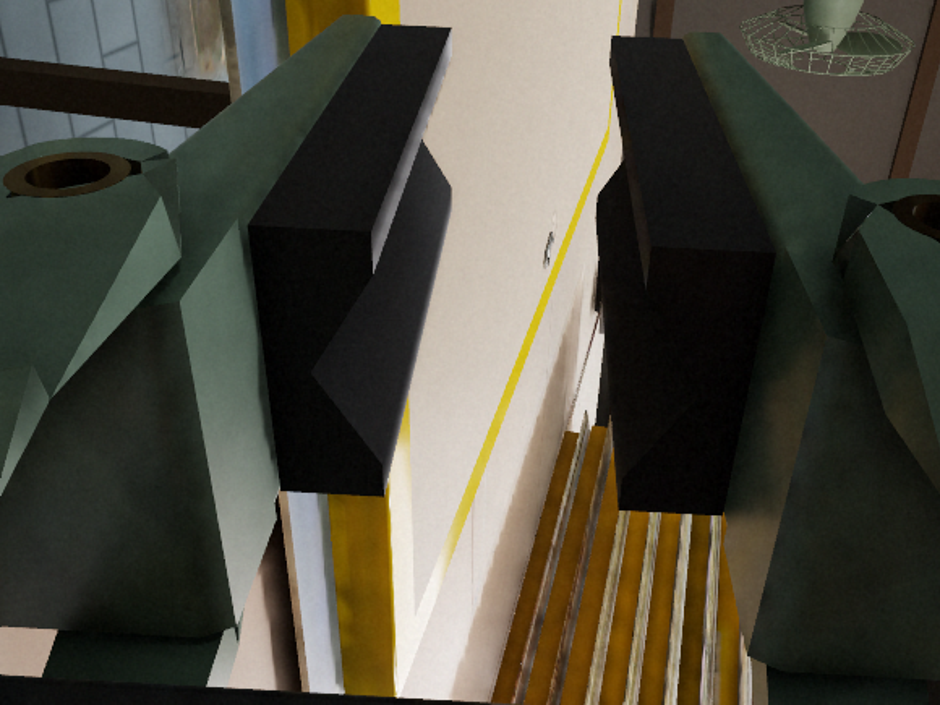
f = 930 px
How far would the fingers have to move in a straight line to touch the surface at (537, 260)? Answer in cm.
31.9 cm
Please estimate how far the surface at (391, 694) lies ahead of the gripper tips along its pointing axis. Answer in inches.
3.0 in
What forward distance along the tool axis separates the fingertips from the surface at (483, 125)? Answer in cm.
16.8 cm
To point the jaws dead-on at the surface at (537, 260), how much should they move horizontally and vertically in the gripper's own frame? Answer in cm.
Left: 0.3 cm and down: 16.0 cm
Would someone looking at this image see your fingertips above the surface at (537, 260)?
Yes
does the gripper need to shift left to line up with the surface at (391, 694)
Yes
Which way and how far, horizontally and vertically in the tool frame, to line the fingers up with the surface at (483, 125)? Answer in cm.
Left: 1.8 cm and down: 5.9 cm
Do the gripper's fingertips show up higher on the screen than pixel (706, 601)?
Yes
